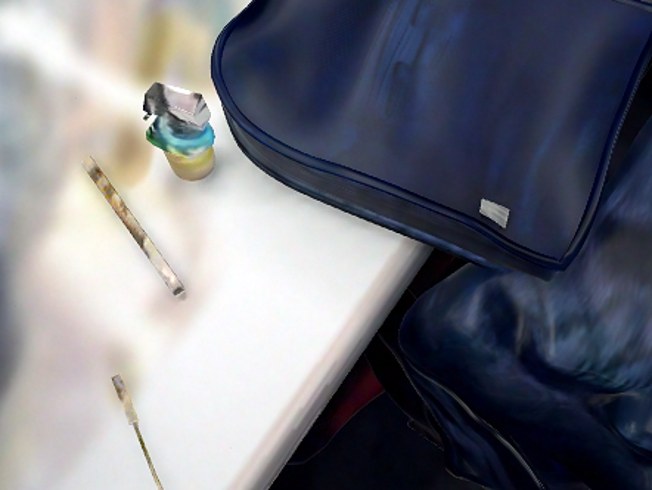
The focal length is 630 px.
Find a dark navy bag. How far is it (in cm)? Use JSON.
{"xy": [458, 160], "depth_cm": 56.7}
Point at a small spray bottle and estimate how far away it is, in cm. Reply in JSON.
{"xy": [180, 135], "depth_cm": 56.5}
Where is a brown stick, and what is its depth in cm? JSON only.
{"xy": [154, 254], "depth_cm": 62.8}
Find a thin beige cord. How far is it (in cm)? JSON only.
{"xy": [124, 391], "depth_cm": 60.4}
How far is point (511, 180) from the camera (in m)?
0.57
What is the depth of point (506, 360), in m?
0.60
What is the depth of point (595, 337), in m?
0.58
